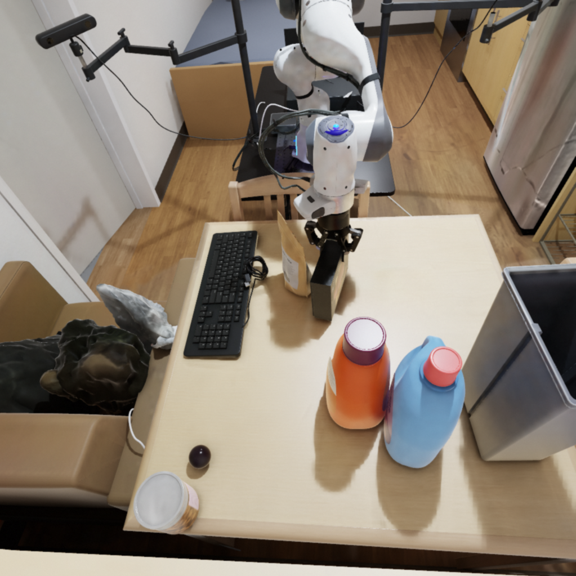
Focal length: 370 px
[request] Quick one: depth of the black keyboard at (205, 341)? Write numbers in words.
[reply] Nine hundred fifty-nine millimetres.
[request] How far does the camera sit from the blue detergent bottle at (414, 443)? Write numbers in words.
[reply] Six hundred forty-two millimetres.
[request] farther from camera: the black jacket at (120, 365) than the clear jar at (164, 502)? Answer yes or no.
[reply] Yes.
[request] How distant is the orange detergent bottle at (357, 402) from the blue detergent bottle at (414, 443)? Write numbers in words.
[reply] One hundred fifteen millimetres.
[request] Quick one: depth of the orange detergent bottle at (357, 402)? Write numbers in words.
[reply] Six hundred eighty-six millimetres.
